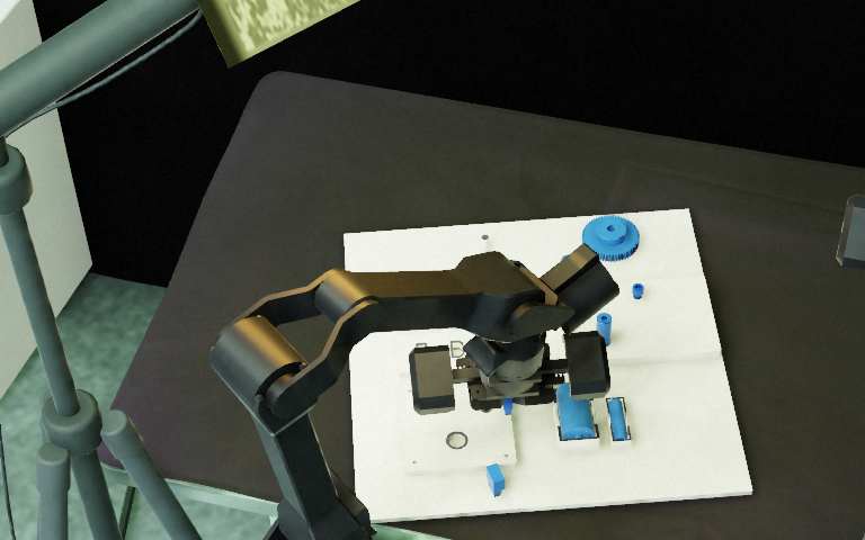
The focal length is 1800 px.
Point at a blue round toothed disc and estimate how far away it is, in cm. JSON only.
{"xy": [608, 245], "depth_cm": 195.9}
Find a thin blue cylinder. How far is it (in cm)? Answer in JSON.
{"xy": [622, 432], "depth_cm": 178.4}
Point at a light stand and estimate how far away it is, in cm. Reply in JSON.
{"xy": [63, 443], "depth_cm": 166.1}
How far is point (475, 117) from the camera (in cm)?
213.0
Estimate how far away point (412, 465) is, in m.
1.773
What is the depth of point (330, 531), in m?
1.560
